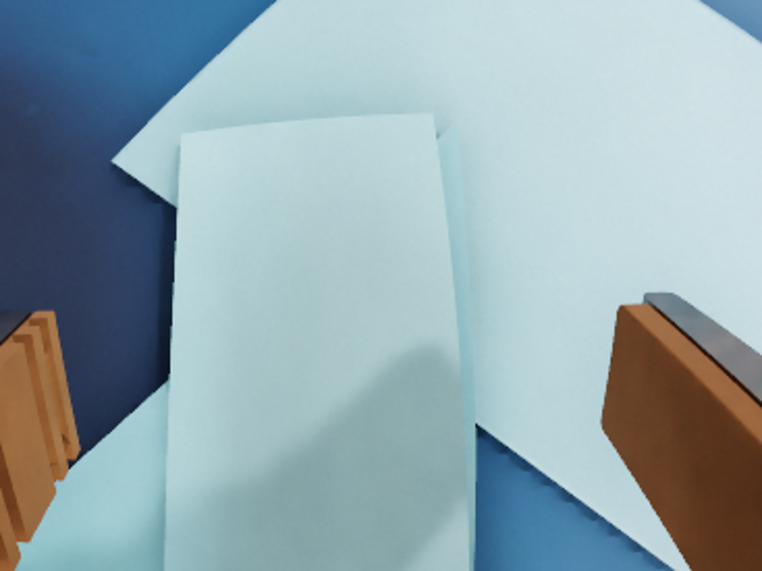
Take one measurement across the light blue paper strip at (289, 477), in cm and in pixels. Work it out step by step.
Actual span ≈ 4.1 cm
Edge pixels: (166, 477), (466, 477)
Span in the image = 466 - 166 = 300 px
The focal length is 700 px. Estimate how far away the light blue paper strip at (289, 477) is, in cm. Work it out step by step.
Distance from the camera = focal length · actual span / span in the image = 700 · 4.1 / 300 = 9.6 cm
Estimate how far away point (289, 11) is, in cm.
12.4
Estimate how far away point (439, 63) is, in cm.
11.8
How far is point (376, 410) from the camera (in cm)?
8.9
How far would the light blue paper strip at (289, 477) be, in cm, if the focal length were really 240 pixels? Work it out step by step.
Distance from the camera = focal length · actual span / span in the image = 240 · 4.1 / 300 = 3.3 cm
